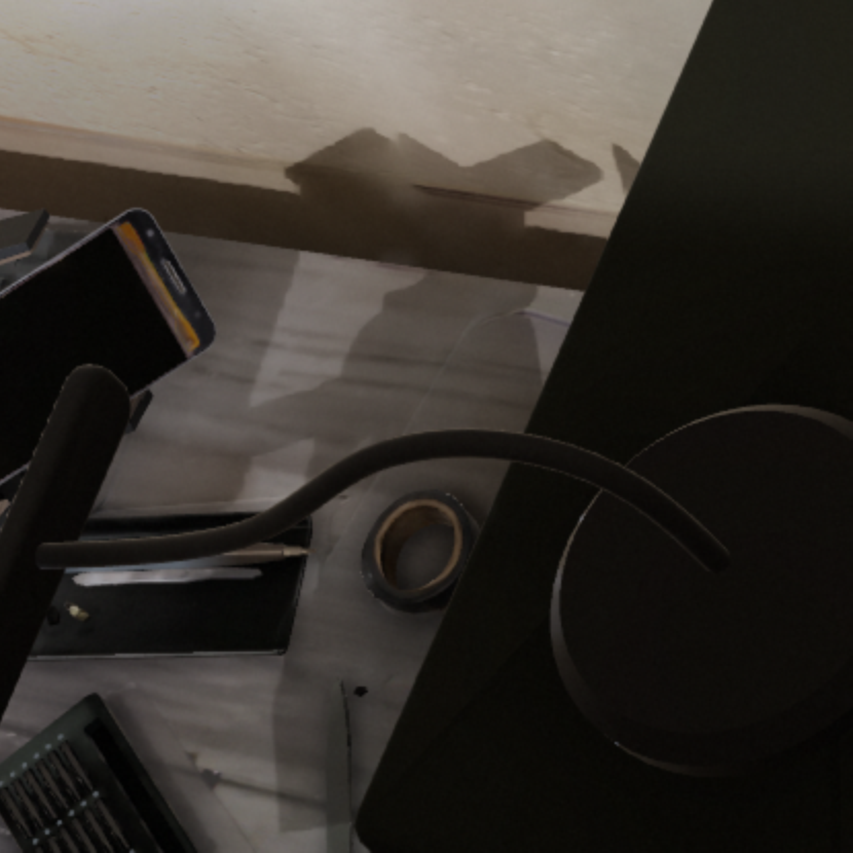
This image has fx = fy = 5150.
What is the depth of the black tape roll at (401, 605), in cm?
213.9
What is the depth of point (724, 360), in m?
1.656
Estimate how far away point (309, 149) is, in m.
2.334
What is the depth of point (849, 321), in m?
1.641
